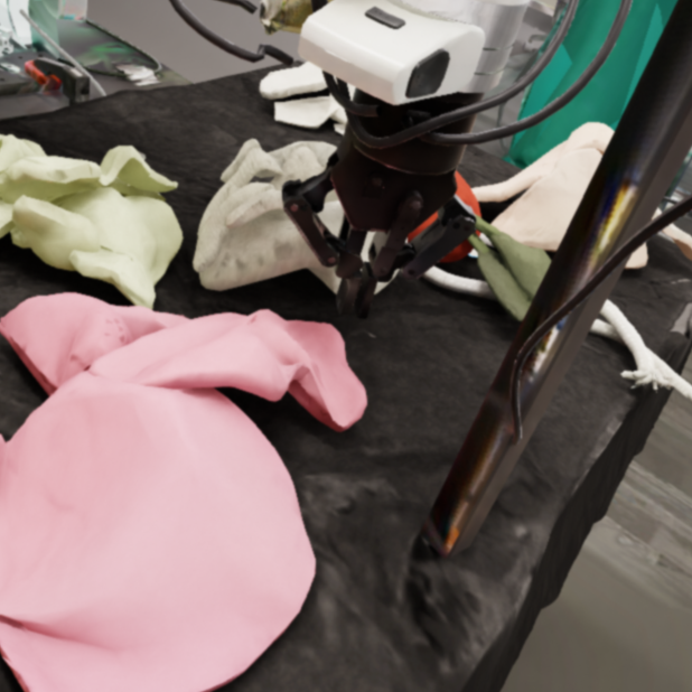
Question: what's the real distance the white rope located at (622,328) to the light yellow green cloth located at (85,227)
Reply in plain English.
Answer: Straight-line distance, the white rope located at (622,328) to the light yellow green cloth located at (85,227): 43.8 cm.

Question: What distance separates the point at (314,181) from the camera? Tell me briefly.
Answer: The point at (314,181) is at a depth of 49.9 cm.

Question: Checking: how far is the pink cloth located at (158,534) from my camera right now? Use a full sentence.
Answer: The pink cloth located at (158,534) is at a depth of 36.6 cm.

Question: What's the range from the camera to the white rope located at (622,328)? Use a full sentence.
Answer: The white rope located at (622,328) sits 67.4 cm from the camera.

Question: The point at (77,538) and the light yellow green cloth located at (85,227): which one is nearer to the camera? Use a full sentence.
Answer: Comparing the point at (77,538) and the light yellow green cloth located at (85,227), the smaller distance from the camera belongs to the point at (77,538).

